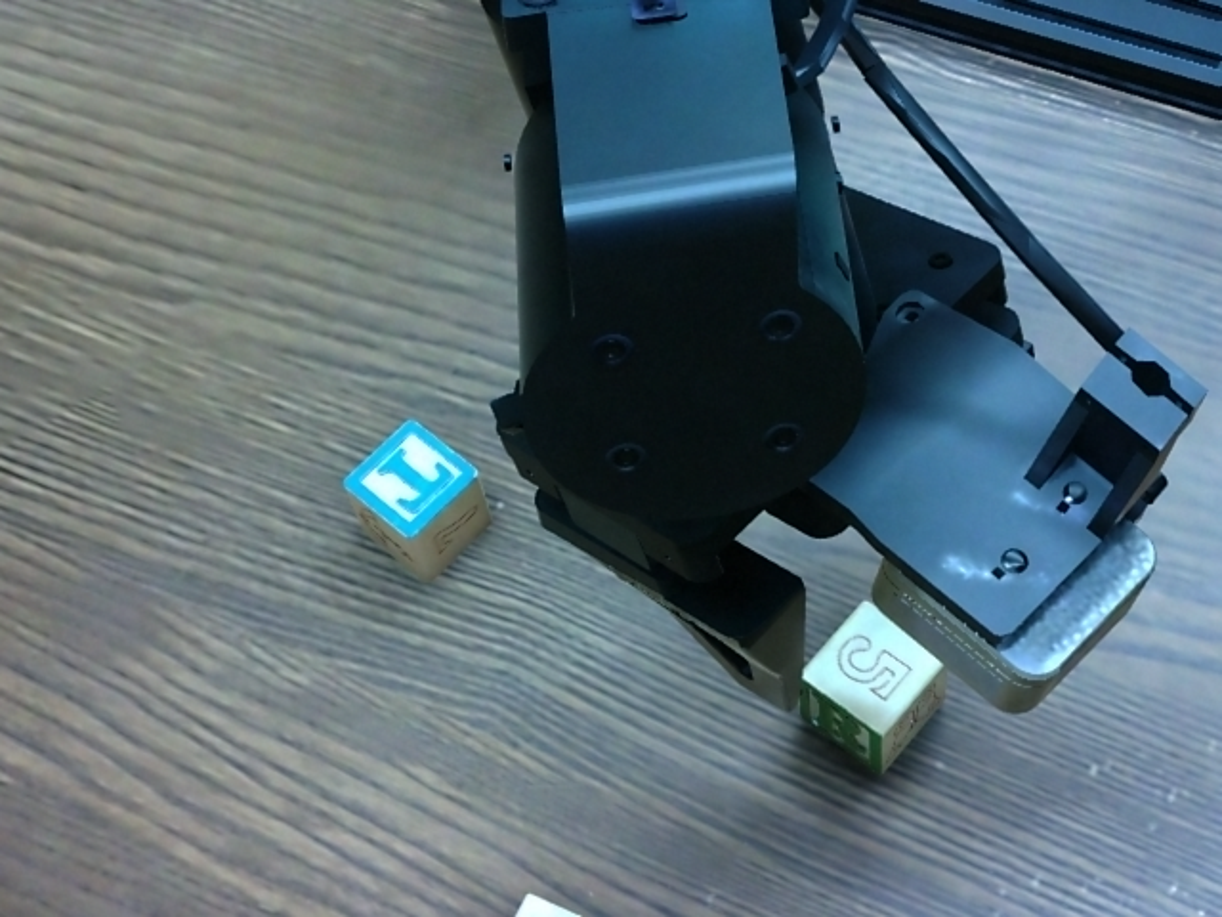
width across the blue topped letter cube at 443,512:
4.2 centimeters.
